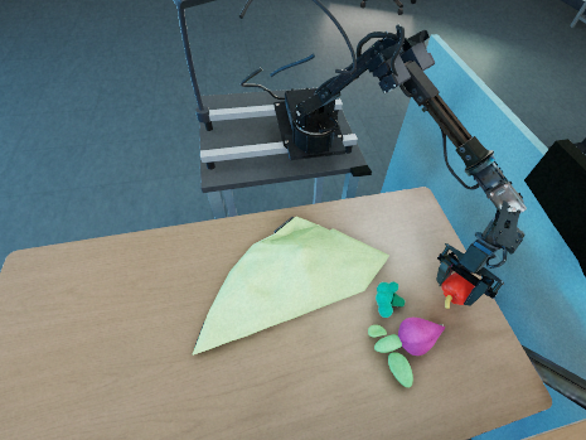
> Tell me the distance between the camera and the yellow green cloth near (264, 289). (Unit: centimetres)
Around 55.7 centimeters.
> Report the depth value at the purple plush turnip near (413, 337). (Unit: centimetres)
Around 48.4 centimeters.
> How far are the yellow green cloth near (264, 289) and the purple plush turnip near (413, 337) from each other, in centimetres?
Around 24.5 centimeters.
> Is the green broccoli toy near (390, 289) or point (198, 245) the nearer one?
The green broccoli toy near (390, 289).
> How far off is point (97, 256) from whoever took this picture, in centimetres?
Around 61.9 centimeters.
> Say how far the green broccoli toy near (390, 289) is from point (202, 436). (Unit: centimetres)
Around 32.8 centimeters.
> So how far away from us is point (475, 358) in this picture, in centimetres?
Around 50.4 centimeters.
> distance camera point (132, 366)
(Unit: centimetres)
Around 51.8 centimeters.
